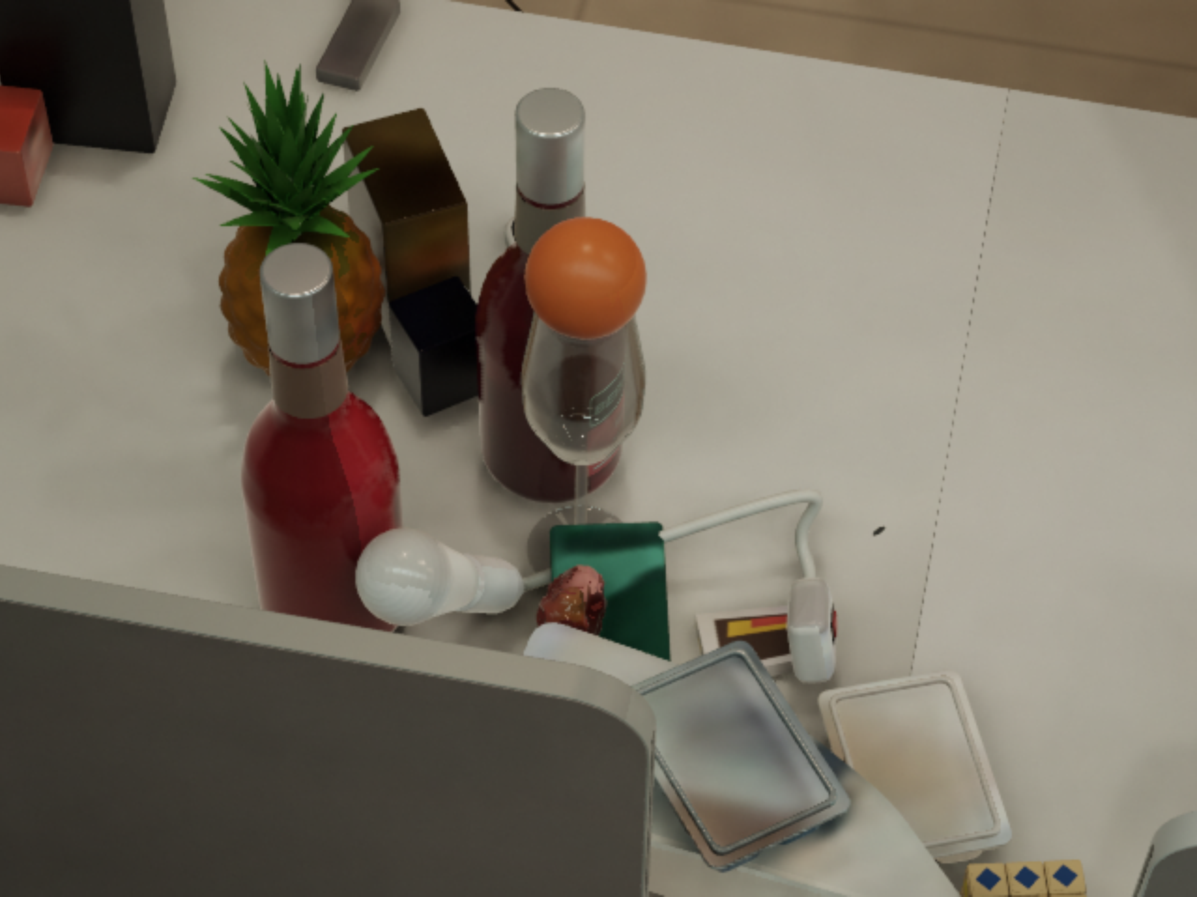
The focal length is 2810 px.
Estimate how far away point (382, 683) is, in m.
1.119
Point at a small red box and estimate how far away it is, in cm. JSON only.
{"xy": [6, 167], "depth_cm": 167.4}
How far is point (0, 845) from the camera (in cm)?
130.4
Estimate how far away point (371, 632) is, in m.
1.118
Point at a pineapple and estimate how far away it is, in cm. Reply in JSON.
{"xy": [285, 202], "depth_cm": 151.4}
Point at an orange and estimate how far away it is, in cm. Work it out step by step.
Pixel: (575, 283)
Endpoints: (542, 234), (629, 321)
Apparent size = sqrt((629 - 542)**2 + (321 - 234)**2) = 123 px
Real size ~ 5.9 cm
Depth = focal length * real size / apparent size = 2810 * 5.9 / 123 = 134.8 cm
